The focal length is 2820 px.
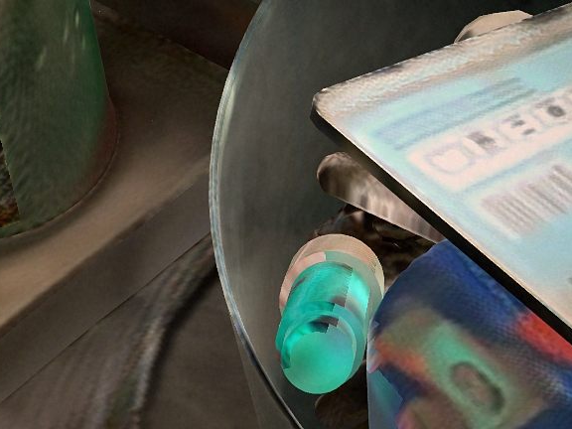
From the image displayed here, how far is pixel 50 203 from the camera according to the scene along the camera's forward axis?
67.3 centimetres

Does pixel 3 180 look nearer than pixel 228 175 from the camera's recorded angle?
No

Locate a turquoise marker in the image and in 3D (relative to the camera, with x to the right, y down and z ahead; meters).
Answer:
(334,301), at (0.009, 0.017, 0.542)

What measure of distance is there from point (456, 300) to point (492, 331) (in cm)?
1.1

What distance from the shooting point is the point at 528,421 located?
1.813 feet

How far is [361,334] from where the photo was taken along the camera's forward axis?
0.540 meters

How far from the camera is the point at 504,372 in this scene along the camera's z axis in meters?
0.562

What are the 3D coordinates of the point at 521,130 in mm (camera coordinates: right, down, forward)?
(52, -18, 618)

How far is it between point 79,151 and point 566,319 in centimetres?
15.3

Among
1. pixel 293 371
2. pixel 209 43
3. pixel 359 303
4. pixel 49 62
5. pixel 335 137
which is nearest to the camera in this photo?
pixel 293 371

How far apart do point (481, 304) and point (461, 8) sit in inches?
5.22

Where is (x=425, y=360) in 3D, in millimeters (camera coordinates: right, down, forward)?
(28, 29, 563)

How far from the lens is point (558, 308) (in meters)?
0.570

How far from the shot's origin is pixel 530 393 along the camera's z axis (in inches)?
21.97

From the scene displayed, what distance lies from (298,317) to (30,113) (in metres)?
0.136

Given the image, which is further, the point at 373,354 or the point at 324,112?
the point at 324,112

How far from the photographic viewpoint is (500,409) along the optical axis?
55.4 cm

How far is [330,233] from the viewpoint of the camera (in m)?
0.659
